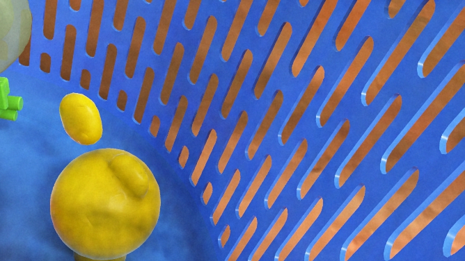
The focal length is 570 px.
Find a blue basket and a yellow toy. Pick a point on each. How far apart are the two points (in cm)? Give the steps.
Blue basket: pixel (17, 156), depth ≈ 36.9 cm
Yellow toy: pixel (88, 195), depth ≈ 26.9 cm
Gap in the image plane ≈ 6.8 cm
Depth gap = 36.9 − 26.9 = 10.0 cm
Straight-line distance = √(gap in the image plane² + depth gap²) = √(6.8² + 10.0²) = 12.1 cm
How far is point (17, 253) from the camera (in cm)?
31.5
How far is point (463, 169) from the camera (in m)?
0.139
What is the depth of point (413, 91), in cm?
18.0
